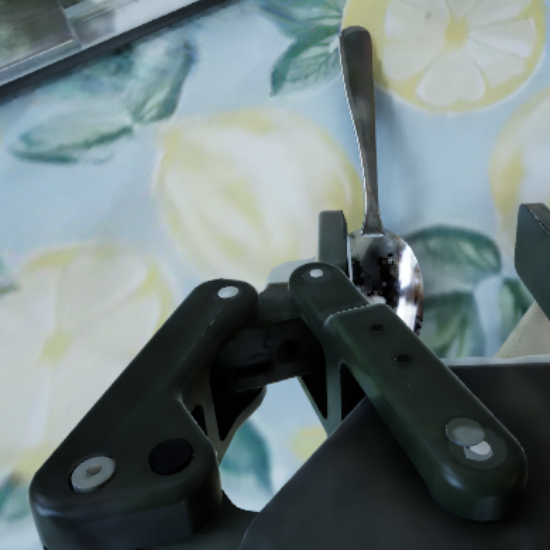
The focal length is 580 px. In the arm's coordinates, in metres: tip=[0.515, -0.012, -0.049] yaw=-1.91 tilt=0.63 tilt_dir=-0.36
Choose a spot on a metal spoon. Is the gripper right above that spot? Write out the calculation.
Metal spoon: at (388, 268)
Where the gripper would land: (413, 249)
Offset right in the image ≈ -0.009 m
Offset up in the image ≈ -0.007 m
Image right, in the arm's axes = (cos(yaw), sin(yaw)) = (cos(-1.91), sin(-1.91)) = (-0.333, -0.943)
Image up, in the arm's axes = (-sin(yaw), cos(yaw)) = (0.943, -0.333)
Move = offset right × image right + offset up × image up = -0.009 × (-0.333, -0.943) + (-0.007) × (0.943, -0.333) = (-0.004, 0.011) m
Goal = tip + move = (0.515, -0.012) + (-0.004, 0.011) = (0.511, -0.001) m
Length of the move = √((-0.004)² + 0.011²) = 0.012 m
Lined up (within 0.02 m)? 0.012 < 0.02, so yes
